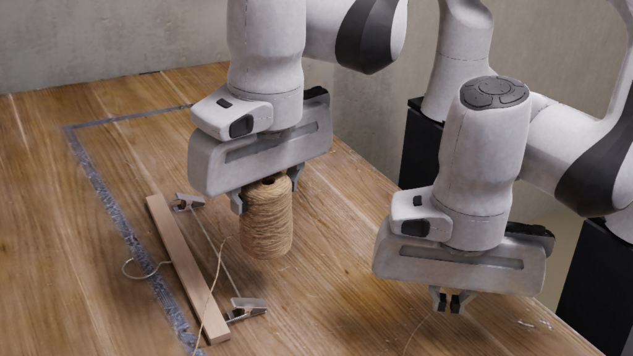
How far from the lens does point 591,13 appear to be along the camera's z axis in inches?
90.25

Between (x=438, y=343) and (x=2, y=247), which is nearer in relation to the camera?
(x=438, y=343)

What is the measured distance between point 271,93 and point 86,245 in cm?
45.5

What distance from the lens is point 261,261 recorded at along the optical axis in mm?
977

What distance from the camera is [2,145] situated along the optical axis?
1245 millimetres

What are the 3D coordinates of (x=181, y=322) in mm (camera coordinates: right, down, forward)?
(-178, 191, 858)

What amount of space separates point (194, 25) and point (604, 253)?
3.476ft

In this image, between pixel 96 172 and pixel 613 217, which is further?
pixel 96 172

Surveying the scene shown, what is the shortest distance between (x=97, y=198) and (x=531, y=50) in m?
1.650

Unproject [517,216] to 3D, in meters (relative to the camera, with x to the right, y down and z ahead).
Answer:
(0.811, 0.156, 2.627)

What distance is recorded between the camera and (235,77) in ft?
2.359

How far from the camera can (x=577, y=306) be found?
117.4 cm

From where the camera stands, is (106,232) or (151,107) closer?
(106,232)

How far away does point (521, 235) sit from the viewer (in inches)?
29.21

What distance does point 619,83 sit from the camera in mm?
647

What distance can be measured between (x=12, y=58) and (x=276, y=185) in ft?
3.016

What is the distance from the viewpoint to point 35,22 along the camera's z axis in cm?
141.8
